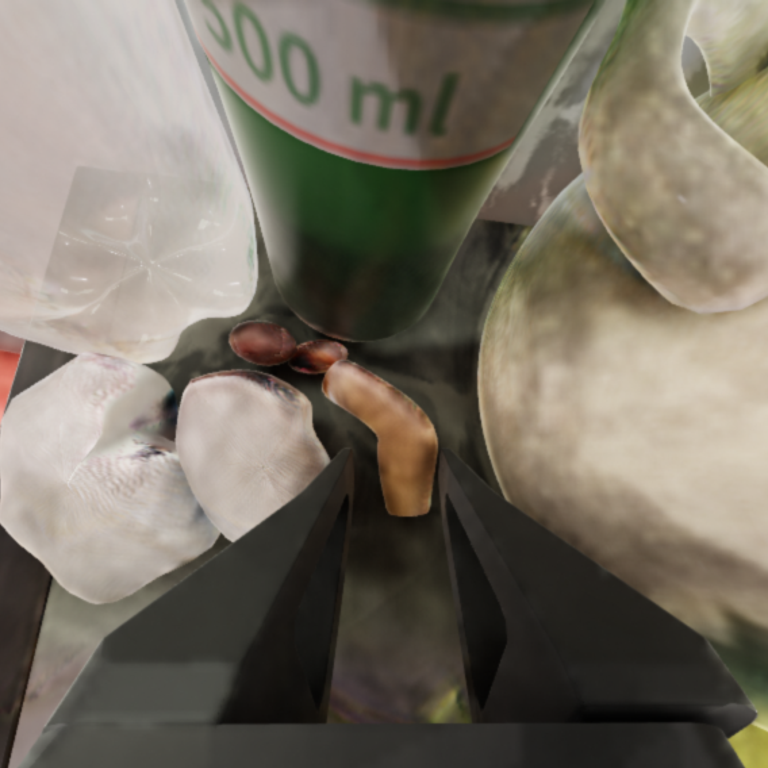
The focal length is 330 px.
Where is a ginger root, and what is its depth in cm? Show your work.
Position in the image: (344, 377)
Edge pixels: (353, 362), (429, 504)
Span in the image = sqrt((429 - 353)**2 + (504 - 362)**2) = 161 px
True span ~ 5.7 cm
Depth = focal length * true span / span in the image = 330 * 5.7 / 161 = 11.7 cm
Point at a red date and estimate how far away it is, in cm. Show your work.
Position in the image: (252, 337)
Edge pixels: (230, 338), (295, 347)
Span in the image = sqrt((295 - 230)**2 + (347 - 338)**2) = 66 px
True span ~ 2.2 cm
Depth = focal length * true span / span in the image = 330 * 2.2 / 66 = 11.0 cm
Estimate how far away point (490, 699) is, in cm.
6.4
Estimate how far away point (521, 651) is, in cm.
4.8
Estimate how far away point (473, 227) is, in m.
0.162
